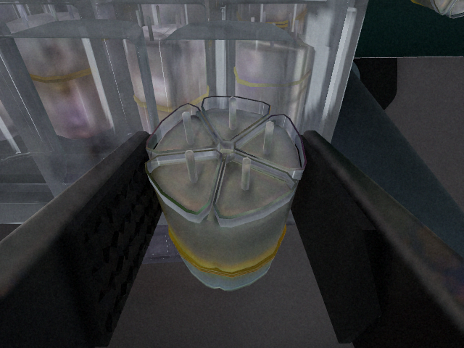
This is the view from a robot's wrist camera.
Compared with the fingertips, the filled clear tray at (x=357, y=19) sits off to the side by 5.5 cm to the right.
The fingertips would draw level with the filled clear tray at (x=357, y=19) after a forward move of 5.6 cm.
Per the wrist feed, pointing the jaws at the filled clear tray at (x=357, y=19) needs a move up.
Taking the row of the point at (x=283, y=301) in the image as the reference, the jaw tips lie above it.
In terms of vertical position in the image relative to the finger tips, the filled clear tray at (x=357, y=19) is further up.
